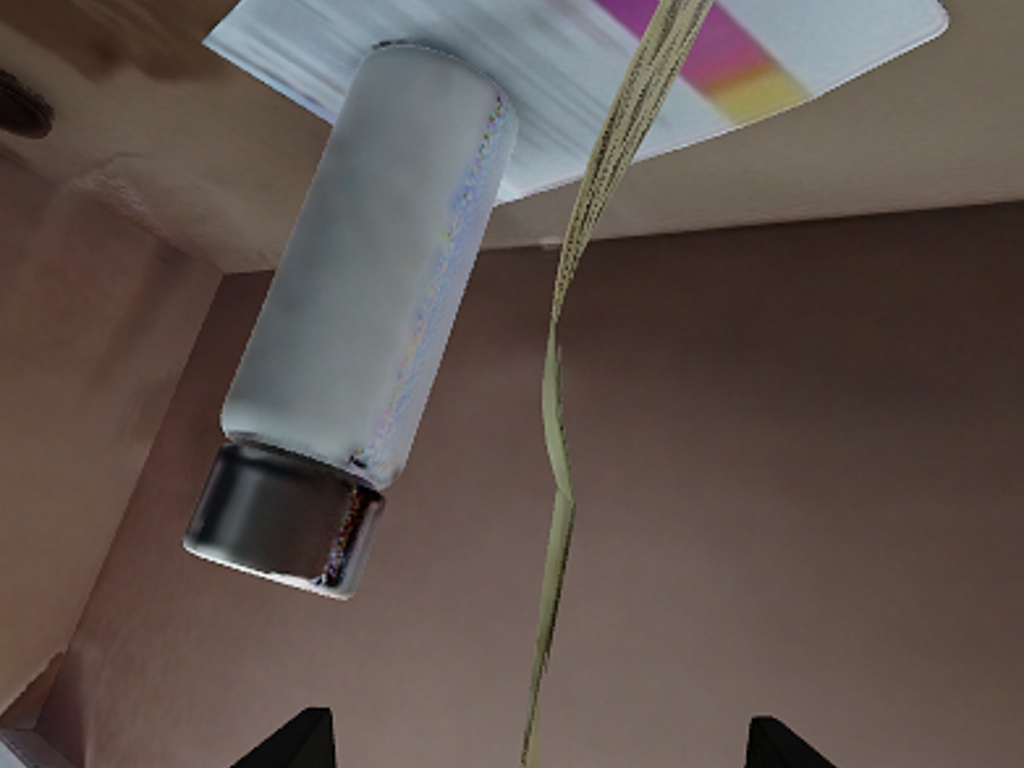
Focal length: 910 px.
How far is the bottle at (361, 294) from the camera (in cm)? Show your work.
True size ≈ 15.0 cm
Opposite edges: (304, 463), (445, 52)
Size in pixels = √((445 - 304)² + (463 - 52)²) = 435 px
Distance from the camera = focal length · true size / size in pixels = 910 · 15.0 / 435 = 31.4 cm
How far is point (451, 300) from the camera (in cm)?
32.1
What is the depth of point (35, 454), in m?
0.603
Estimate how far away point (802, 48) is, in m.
0.264
